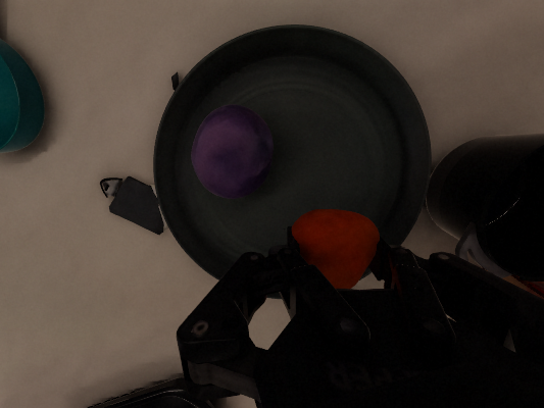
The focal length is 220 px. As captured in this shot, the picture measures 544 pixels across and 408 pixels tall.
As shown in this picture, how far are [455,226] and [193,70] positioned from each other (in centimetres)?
26.0

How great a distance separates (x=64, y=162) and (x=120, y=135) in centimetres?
7.3

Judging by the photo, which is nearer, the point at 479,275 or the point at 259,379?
the point at 259,379

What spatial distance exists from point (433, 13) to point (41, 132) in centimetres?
39.2

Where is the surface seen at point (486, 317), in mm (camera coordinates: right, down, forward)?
(93, 49, 95)

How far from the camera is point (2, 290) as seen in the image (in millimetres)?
290

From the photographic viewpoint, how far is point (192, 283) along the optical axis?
0.279 metres

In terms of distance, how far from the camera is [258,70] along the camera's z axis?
0.654 ft

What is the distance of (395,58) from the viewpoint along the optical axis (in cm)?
20.2

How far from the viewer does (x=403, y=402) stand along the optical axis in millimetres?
37

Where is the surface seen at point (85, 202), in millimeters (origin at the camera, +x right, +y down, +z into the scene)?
(-212, -2, 251)

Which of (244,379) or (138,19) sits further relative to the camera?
(138,19)

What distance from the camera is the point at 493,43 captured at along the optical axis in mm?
197

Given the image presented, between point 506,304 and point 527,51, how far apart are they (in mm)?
252

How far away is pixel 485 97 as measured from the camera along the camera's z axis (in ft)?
0.687

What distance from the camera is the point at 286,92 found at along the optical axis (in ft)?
0.672

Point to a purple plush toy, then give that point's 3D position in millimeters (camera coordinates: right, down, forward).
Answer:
[218, 146], at (-37, -40, 153)

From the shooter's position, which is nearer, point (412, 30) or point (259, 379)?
point (259, 379)
